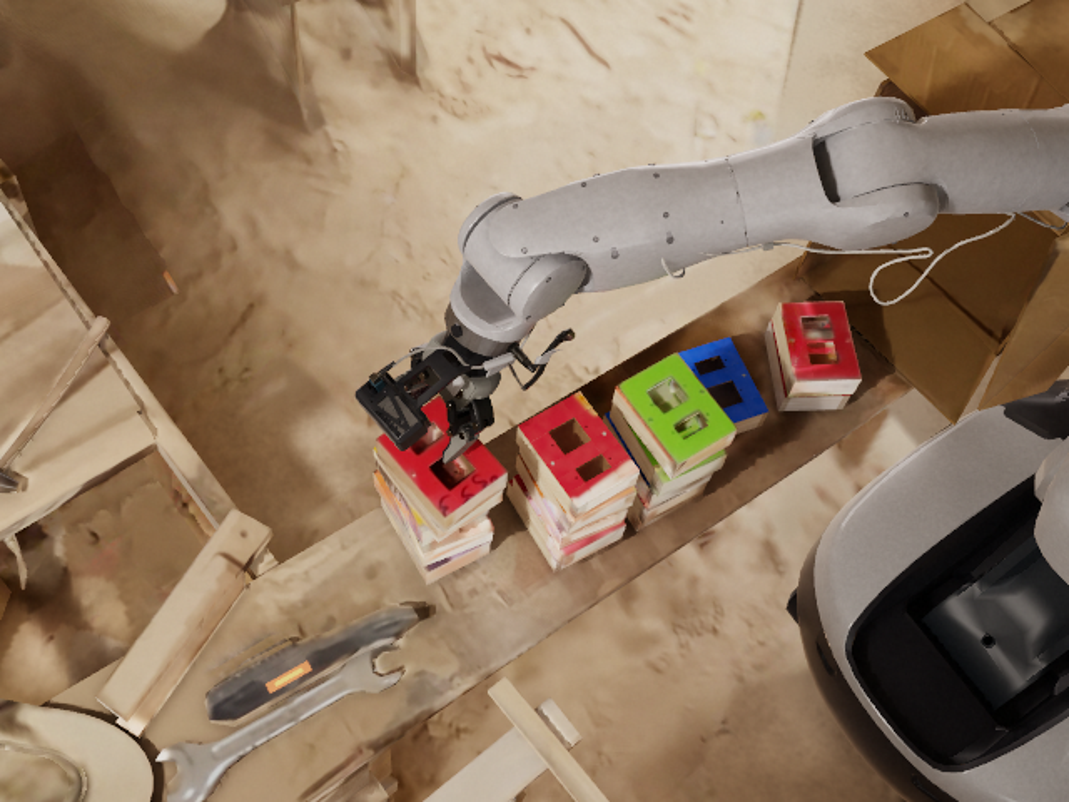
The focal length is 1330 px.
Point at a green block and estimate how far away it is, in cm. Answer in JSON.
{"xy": [692, 433], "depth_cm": 145.5}
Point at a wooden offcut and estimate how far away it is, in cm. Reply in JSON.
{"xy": [169, 629], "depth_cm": 144.4}
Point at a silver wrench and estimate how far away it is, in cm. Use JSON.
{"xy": [191, 774], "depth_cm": 138.8}
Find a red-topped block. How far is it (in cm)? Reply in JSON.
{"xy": [578, 478], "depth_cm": 138.1}
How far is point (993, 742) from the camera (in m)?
2.02
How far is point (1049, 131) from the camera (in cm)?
118.1
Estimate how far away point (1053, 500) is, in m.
1.53
